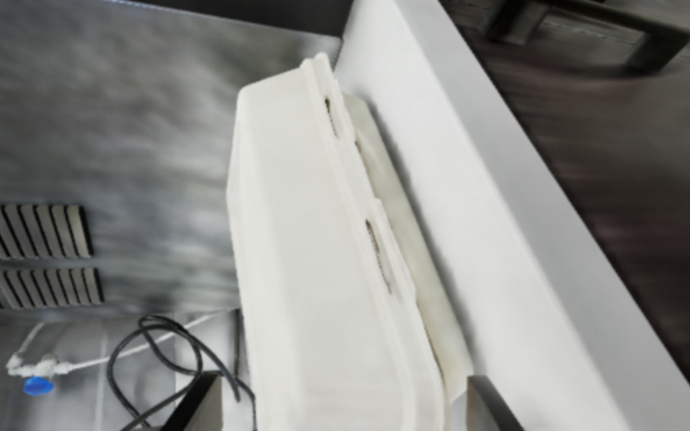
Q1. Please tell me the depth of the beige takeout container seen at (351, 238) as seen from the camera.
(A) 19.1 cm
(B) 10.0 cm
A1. A

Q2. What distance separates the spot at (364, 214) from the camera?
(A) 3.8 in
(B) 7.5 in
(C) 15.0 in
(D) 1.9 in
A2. B

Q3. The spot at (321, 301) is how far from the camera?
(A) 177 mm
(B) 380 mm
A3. A

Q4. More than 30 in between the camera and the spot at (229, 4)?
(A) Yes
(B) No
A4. B

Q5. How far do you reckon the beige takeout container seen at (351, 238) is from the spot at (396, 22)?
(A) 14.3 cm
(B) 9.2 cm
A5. A

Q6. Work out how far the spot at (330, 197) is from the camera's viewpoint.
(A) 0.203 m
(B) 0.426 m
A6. A

